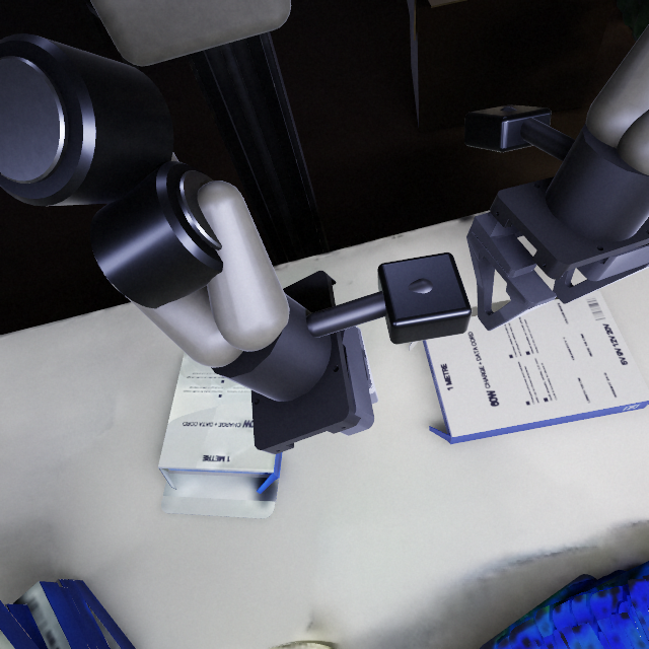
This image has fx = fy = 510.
The distance from the camera to the spot at (x=311, y=245) is 953 mm.
The spot at (x=242, y=134) is at a depth of 721 mm.
The spot at (x=175, y=285) and the spot at (x=242, y=134) sit about 543 mm from each other.
The depth of the spot at (x=556, y=153) is 316 mm.
The distance from the spot at (x=311, y=245) to the spot at (x=285, y=211) is 123 mm.
